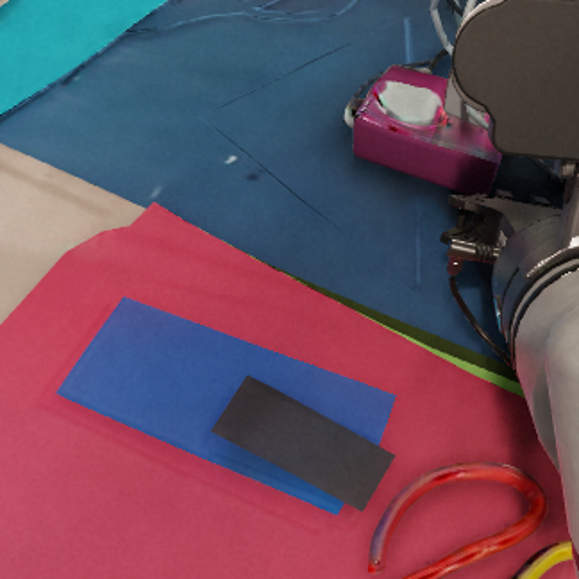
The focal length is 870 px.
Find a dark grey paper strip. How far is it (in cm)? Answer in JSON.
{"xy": [268, 411], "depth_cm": 44.2}
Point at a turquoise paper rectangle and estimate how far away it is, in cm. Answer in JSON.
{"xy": [16, 47], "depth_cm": 62.0}
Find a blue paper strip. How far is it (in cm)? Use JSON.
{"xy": [149, 374], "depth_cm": 45.4}
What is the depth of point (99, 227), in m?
0.52
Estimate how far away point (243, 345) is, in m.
0.47
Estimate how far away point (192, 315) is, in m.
0.48
